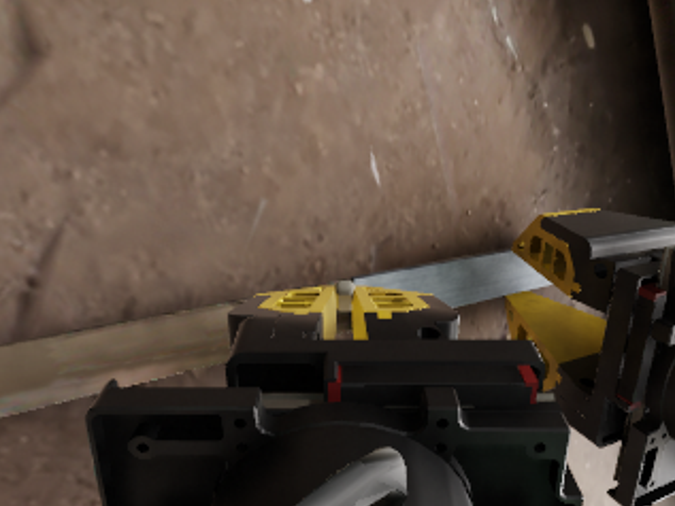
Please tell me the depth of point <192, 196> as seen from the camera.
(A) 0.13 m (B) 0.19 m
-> B
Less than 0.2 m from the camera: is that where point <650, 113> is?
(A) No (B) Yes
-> A
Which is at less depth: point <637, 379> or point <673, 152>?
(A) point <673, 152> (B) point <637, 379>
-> B
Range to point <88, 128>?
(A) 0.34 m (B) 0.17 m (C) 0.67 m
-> B
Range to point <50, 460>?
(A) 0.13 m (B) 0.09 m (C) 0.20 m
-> C
